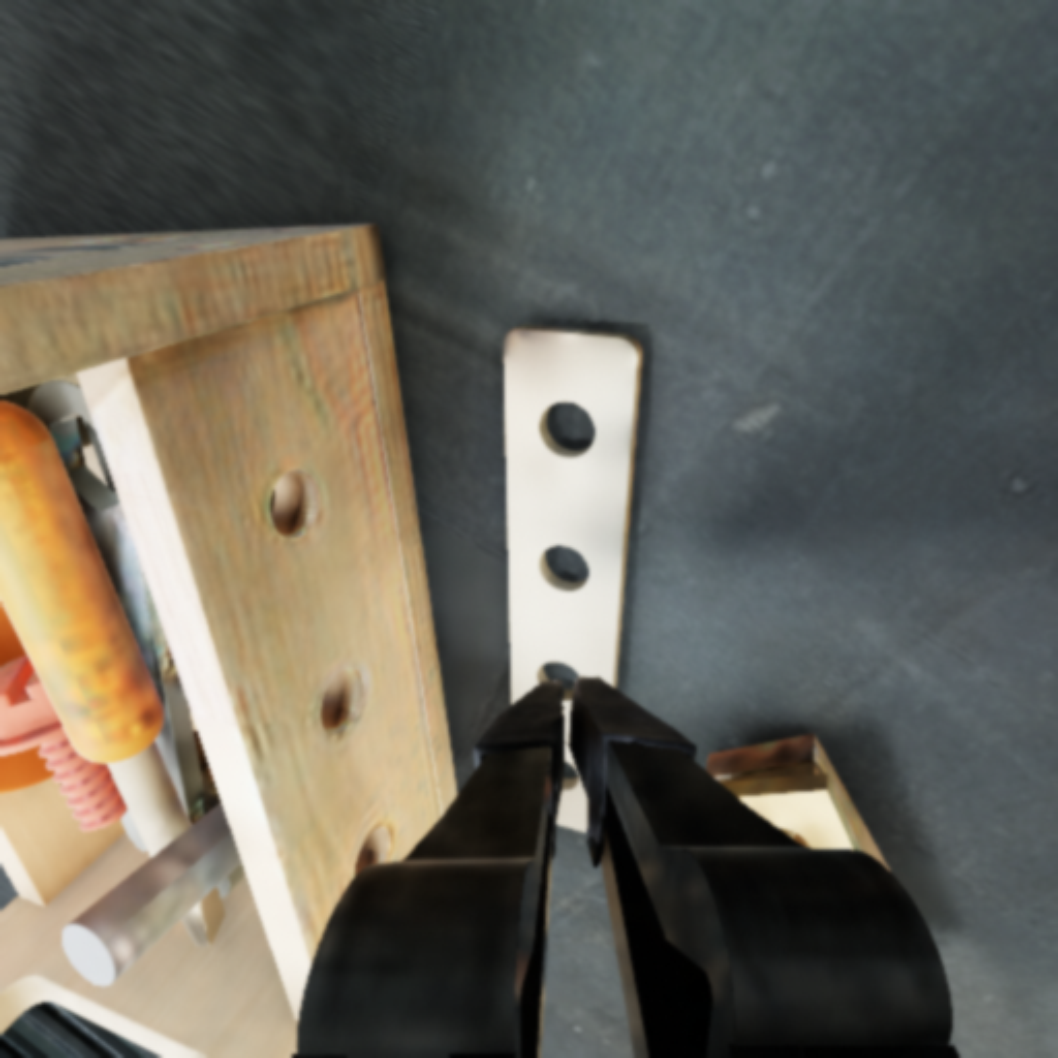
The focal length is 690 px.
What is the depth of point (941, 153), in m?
0.116
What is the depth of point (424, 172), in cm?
14.7
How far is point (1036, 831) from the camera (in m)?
0.164
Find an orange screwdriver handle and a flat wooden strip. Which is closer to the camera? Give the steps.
Orange screwdriver handle: at (67, 602), depth ≈ 14.4 cm
Flat wooden strip: at (585, 614), depth ≈ 17.6 cm
Comparison: 14.4 < 17.6
Answer: orange screwdriver handle
